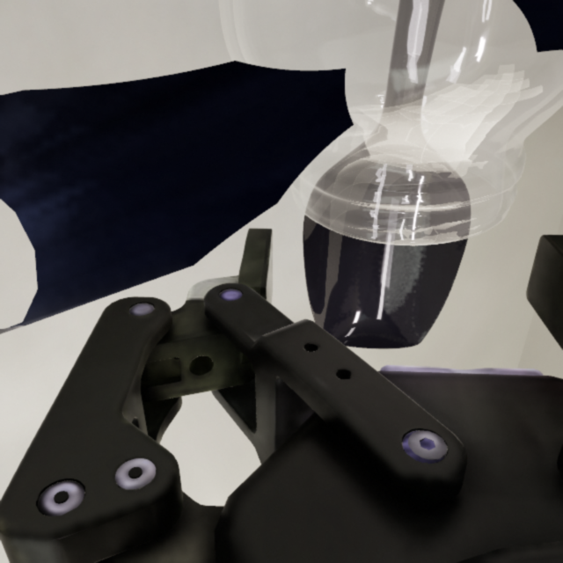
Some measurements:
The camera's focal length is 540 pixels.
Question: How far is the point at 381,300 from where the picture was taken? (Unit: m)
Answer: 0.208 m

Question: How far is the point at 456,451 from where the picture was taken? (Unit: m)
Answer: 0.074 m

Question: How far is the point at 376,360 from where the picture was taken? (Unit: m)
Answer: 1.077 m

